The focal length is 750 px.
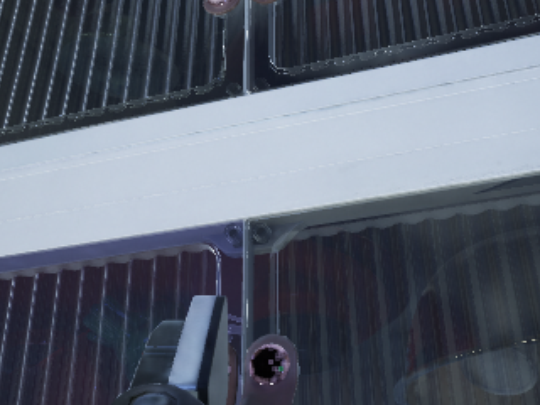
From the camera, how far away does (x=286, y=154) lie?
1.038 ft

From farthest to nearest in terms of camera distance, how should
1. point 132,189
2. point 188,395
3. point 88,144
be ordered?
point 88,144 > point 132,189 > point 188,395

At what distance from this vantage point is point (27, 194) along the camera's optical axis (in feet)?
1.163

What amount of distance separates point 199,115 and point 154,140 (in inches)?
0.95

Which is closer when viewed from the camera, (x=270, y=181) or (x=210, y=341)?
(x=210, y=341)

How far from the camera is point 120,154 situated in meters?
0.347

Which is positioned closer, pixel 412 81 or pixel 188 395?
pixel 188 395

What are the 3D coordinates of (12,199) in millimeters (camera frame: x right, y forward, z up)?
(-121, 356, 1)

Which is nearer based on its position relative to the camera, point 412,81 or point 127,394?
point 127,394

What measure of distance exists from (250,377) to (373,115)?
0.384 ft

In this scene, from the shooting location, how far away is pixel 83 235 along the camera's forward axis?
0.332m

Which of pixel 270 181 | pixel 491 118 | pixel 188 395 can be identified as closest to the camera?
pixel 188 395

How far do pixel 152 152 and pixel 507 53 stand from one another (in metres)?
0.161

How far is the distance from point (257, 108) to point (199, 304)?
0.649ft

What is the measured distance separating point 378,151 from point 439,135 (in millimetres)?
25

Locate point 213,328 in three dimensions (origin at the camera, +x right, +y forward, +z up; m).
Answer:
(-0.010, 0.135, -0.022)

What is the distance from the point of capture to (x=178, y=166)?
13.09 inches

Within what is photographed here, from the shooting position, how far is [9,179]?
0.363 meters

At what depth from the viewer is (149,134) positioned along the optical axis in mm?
347

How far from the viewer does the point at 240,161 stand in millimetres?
323

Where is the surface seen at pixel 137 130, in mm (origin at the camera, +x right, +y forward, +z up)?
(-62, 350, 34)

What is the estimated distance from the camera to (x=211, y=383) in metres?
0.123

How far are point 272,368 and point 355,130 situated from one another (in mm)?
103
